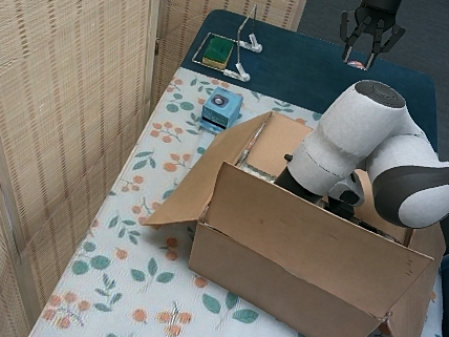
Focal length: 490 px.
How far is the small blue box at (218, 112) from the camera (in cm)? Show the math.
Real size: about 10.6 cm
Edge pixels: (211, 131), (228, 91)
Size in pixels = sqrt((228 - 211)^2 + (131 - 91)^2) = 43 px
Depth = focal length * real size / size in pixels = 490 * 10.6 / 43 = 120.8 cm
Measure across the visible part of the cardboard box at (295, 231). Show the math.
Real size: about 50.9 cm
Edge pixels: (198, 159), (423, 326)
Size in pixels = sqrt((423 - 198)^2 + (326 - 159)^2) = 280 px
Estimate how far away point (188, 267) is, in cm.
95.4
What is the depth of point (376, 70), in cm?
144.7
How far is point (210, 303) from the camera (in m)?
0.920
